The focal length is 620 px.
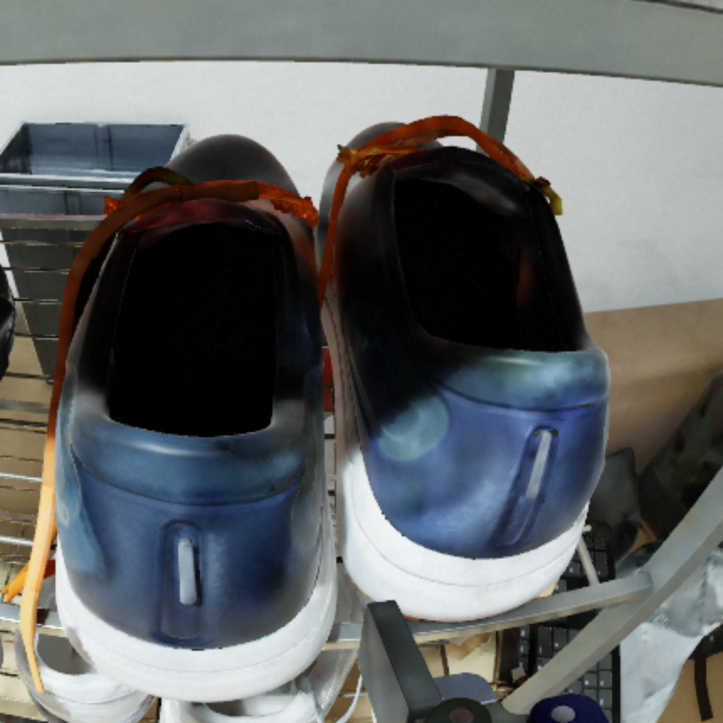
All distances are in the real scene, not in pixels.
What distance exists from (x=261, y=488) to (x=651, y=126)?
925mm

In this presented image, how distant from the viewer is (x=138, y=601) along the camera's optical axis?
0.441 feet

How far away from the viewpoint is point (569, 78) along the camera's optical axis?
761 mm

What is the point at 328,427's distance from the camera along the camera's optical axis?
1.571 ft

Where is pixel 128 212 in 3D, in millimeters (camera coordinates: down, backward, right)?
(-45, -178, -72)

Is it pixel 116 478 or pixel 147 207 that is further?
pixel 147 207

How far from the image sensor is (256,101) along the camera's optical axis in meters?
0.703

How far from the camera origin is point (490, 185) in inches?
9.45

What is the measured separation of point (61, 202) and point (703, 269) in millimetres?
1089

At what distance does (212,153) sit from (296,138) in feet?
1.506

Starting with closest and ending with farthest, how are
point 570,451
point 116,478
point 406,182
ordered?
point 116,478 → point 570,451 → point 406,182

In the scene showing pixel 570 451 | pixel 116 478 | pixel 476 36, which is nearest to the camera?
pixel 476 36

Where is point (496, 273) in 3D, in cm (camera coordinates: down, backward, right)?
(-4.6, -34.8, 7.8)

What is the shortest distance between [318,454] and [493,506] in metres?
0.051

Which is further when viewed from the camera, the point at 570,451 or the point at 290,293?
the point at 290,293

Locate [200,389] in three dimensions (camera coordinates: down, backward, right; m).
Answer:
(0.012, -0.250, -0.065)

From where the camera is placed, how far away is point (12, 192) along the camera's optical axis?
0.576 meters

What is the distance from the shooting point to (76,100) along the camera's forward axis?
2.140 ft

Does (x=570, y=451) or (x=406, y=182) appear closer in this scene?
(x=570, y=451)

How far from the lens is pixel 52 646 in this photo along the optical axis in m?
0.323

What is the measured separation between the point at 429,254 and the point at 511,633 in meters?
0.466

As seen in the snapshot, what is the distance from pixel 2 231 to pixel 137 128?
208 millimetres

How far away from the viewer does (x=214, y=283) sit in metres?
0.294
